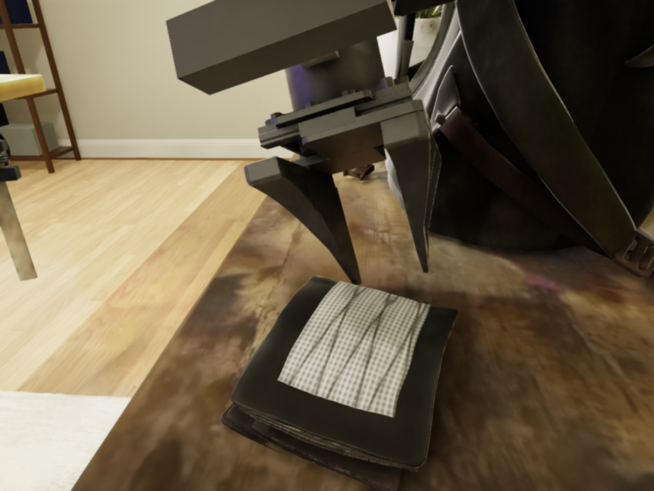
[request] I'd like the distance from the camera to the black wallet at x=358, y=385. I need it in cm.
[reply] 20.9
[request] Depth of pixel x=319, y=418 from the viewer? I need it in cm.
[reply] 20.0
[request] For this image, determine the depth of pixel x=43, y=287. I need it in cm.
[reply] 186.2
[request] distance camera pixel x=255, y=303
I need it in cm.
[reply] 31.7
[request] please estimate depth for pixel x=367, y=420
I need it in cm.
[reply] 19.8
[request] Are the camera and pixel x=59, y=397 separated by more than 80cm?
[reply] yep
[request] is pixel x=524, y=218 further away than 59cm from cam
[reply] nope
